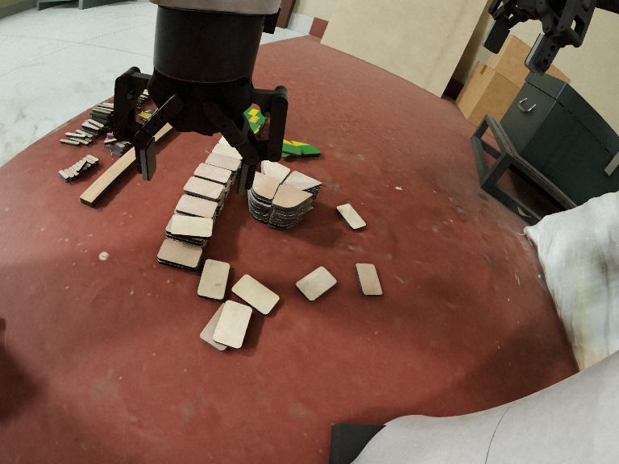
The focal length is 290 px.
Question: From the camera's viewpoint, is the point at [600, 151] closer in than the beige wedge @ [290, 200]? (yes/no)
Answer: No

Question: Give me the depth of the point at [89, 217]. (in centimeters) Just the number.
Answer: 29.8

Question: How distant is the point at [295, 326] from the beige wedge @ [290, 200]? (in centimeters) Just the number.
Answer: 15.2

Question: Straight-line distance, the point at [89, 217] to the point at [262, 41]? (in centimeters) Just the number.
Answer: 116.3

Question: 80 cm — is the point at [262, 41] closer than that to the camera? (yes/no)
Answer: No

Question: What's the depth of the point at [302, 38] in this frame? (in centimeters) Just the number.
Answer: 134.0

